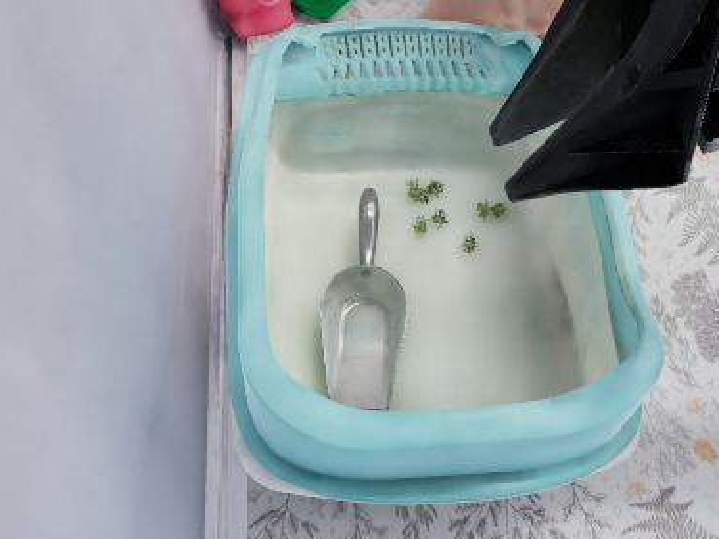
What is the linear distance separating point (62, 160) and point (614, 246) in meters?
0.350

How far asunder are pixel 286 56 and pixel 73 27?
24.2cm

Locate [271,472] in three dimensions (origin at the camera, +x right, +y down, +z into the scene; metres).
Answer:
(-0.060, 0.148, 0.336)

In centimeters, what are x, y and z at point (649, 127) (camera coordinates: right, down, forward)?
(13.0, -5.9, 22.7)

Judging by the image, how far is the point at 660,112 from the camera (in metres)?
0.221

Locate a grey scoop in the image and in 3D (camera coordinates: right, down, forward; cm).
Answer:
(353,325), at (-0.2, 6.4, 50.0)

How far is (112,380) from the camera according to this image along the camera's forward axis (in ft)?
1.023

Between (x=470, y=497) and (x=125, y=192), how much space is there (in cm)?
32.0

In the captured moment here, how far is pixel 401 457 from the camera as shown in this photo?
0.965 ft

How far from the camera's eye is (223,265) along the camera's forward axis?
1.880 ft

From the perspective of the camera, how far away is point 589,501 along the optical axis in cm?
40.2

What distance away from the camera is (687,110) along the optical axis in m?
0.205

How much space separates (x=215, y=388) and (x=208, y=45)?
17.16 inches

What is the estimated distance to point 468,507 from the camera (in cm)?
40.4

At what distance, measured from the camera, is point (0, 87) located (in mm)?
264
